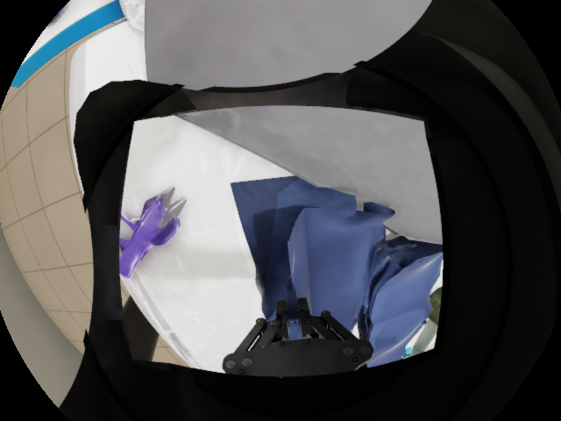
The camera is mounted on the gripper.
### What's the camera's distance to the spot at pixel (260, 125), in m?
0.119 meters

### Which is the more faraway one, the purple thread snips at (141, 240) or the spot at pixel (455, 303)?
The purple thread snips at (141, 240)

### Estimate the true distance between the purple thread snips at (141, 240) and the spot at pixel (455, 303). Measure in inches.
8.0 inches

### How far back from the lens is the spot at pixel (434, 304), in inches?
11.0 inches

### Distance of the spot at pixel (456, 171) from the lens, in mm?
14 millimeters

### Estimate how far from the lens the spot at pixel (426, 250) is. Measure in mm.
189 millimeters

